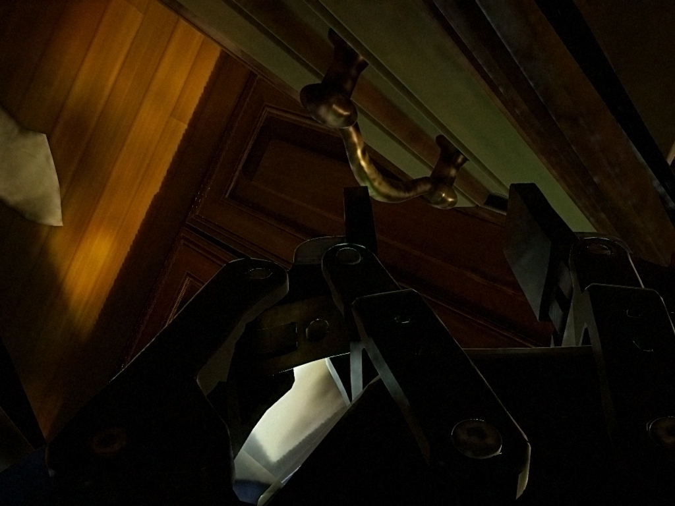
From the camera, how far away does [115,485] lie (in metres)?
0.075

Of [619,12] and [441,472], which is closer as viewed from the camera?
[441,472]

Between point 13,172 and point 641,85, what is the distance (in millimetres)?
851

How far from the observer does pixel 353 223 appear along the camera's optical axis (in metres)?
0.142

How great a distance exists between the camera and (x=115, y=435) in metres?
0.081

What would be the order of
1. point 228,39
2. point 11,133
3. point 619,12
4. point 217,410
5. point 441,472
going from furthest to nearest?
point 11,133 > point 619,12 > point 228,39 > point 217,410 > point 441,472

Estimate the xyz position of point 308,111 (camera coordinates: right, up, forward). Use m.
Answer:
(-0.008, 0.042, 0.181)

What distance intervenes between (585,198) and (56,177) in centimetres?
90.1

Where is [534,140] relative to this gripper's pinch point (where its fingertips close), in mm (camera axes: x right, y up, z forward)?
(30, 23, 7)

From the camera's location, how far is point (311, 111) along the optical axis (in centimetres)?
17.9

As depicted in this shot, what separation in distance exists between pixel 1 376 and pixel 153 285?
33.8 cm

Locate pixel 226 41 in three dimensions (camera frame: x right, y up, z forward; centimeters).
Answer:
(-4.1, 7.9, 22.8)

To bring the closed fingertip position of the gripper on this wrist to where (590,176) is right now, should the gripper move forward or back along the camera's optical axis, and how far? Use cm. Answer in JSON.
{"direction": "forward", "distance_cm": 2.0}

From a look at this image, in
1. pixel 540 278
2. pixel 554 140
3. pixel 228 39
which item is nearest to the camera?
pixel 540 278

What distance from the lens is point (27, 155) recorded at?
898 millimetres

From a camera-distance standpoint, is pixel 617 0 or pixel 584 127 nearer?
pixel 584 127

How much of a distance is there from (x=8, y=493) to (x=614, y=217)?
0.204 meters

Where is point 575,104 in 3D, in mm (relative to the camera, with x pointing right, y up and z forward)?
(54, 34, 139)

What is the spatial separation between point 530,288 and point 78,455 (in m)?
0.106

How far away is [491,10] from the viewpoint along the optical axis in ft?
0.369

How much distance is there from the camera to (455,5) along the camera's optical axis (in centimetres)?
11.5

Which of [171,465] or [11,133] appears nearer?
[171,465]

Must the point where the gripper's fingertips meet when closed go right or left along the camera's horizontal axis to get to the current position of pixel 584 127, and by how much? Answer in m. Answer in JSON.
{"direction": "right", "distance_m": 0.033}

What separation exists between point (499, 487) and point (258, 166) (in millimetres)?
894

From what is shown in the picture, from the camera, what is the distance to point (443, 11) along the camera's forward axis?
0.118m

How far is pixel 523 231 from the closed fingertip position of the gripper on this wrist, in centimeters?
2.7

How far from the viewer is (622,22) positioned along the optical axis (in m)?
0.333
